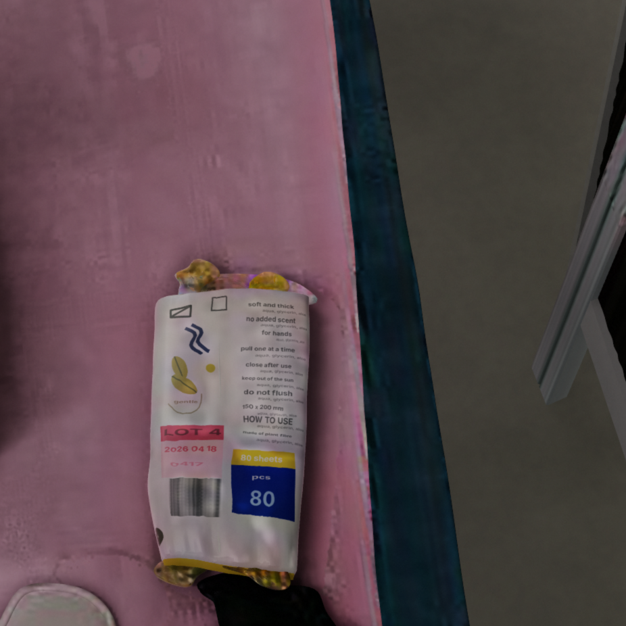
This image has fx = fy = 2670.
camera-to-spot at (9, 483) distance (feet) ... 5.8
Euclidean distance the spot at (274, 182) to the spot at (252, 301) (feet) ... 0.4
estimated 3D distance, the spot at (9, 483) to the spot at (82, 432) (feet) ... 0.2
